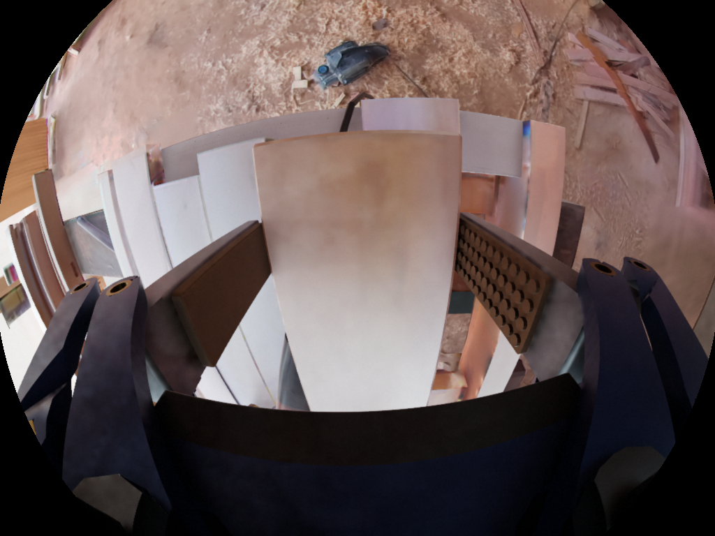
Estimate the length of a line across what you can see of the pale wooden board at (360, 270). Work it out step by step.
True size ≈ 6.8 cm
Endpoints: (271, 275), (454, 266)
Size in the image = √((454 - 271)² + (275 - 266)²) = 183 px
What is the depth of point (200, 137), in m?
0.20
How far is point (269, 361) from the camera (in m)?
0.28
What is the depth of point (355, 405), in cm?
12.5
